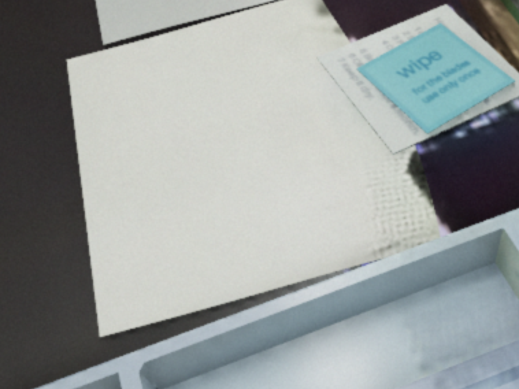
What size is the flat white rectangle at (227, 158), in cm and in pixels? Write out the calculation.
Real span ≈ 13.2 cm
Endpoints: (83, 198), (366, 120)
Span in pixels = √((366 − 83)² + (198 − 120)²) = 294 px
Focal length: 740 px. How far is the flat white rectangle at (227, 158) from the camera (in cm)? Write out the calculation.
Distance = focal length × real span / span in pixels = 740 × 13.2 / 294 = 33.2 cm
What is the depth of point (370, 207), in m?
0.31
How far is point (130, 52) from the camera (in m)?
0.39
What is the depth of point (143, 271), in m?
0.30
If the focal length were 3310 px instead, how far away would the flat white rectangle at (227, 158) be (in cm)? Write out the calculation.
Distance = focal length × real span / span in pixels = 3310 × 13.2 / 294 = 148.6 cm
